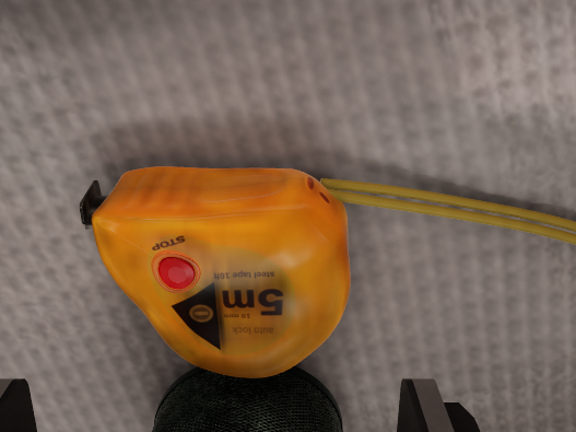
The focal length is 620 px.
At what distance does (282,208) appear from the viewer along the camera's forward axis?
177 millimetres

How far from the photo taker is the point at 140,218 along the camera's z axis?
176mm

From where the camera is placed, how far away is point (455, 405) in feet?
0.444

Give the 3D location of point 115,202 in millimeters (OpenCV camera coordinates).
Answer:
(-51, -4, 183)

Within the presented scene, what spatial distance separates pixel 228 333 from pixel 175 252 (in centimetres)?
3.4

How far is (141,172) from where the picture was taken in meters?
0.198

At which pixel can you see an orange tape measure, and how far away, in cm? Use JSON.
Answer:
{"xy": [258, 271], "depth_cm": 18.3}

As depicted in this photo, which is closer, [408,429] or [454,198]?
[408,429]

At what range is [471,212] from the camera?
20.2 centimetres

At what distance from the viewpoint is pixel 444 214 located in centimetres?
20.1

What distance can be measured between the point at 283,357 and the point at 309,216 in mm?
52

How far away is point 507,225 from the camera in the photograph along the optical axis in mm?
204

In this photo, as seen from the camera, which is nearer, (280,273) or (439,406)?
(439,406)

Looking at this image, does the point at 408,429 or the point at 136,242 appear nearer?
the point at 408,429

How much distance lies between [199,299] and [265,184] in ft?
0.132

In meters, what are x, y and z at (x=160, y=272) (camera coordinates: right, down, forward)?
(-0.038, 0.017, 0.182)

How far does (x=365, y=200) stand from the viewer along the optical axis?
19.5 cm

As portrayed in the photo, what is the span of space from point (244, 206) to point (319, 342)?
5.4 cm
